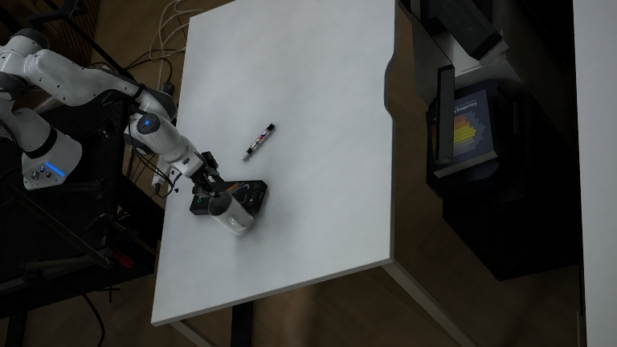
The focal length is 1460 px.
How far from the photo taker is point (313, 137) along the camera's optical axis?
434.1cm

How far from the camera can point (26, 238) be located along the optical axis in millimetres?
4554

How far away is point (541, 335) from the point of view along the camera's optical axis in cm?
444.1

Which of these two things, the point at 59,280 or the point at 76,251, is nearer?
the point at 76,251

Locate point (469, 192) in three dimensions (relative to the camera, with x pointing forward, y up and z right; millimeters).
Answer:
(4309, -56, 475)

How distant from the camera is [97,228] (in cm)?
439.5

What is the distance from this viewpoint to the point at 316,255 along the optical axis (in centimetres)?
408.0

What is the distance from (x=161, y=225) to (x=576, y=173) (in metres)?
1.350

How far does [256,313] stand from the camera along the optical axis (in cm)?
509.9

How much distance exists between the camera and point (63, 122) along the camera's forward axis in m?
4.775

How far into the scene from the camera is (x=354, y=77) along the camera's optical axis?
172.69 inches

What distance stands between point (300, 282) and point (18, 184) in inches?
41.93

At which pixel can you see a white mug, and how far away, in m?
(229, 214), 4.195 m

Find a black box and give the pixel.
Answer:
[465, 16]

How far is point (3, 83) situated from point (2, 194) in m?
0.833

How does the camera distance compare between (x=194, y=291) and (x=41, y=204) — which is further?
(x=41, y=204)

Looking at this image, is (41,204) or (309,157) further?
(41,204)

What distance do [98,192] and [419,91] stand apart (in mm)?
1034

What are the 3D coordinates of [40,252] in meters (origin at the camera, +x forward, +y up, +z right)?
(4.479, -0.243, -0.822)
